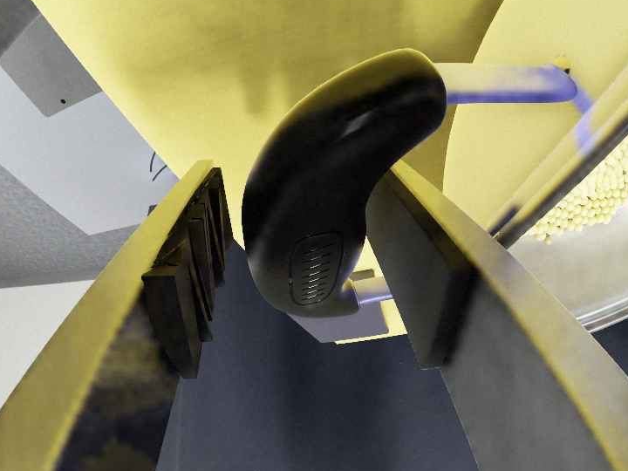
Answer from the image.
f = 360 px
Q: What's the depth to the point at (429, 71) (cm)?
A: Roughly 4 centimeters.
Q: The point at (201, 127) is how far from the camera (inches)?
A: Estimated at 5 inches.
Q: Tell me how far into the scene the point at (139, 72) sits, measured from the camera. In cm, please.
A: The point at (139, 72) sits about 11 centimeters away.
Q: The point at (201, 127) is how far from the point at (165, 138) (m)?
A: My estimate is 0.02 meters.
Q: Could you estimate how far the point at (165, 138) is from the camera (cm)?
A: About 14 centimeters from the camera.
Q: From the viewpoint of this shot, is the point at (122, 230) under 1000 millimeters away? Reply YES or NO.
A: NO.
